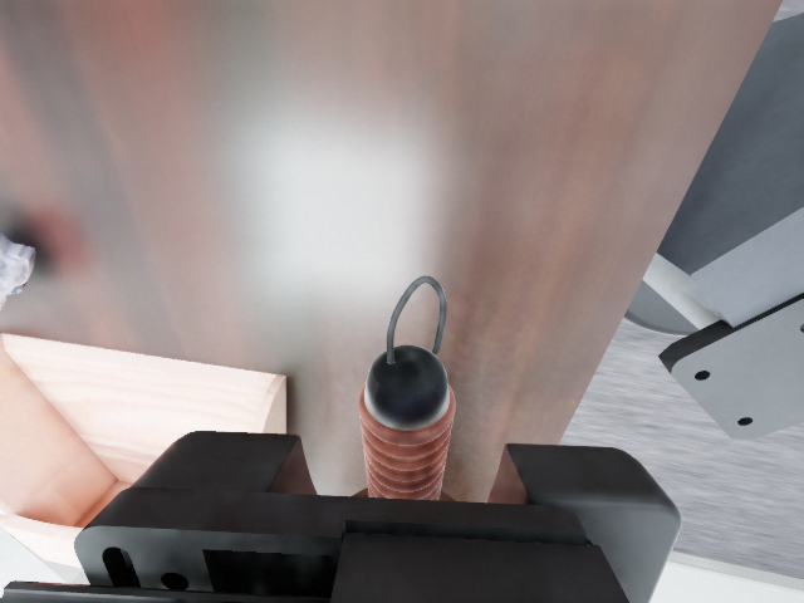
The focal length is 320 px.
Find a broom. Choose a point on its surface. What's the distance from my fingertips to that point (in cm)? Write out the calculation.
Where the fingertips would meet: pixel (402, 494), depth ≈ 14.5 cm
Broom: pixel (406, 385), depth ≈ 7.5 cm
Ahead = object depth - fingertip depth = 7.5 - 14.5 = -7.0 cm
Right of the fingertips ≈ 0.1 cm
Down from the fingertips ≈ -6.8 cm
Straight-line distance = √(ahead² + right² + down²) = √((-7.0)² + 0.1² + (-6.8)²) = 9.8 cm
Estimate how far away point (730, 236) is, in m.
0.12
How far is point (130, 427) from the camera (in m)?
0.24
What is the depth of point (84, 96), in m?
0.13
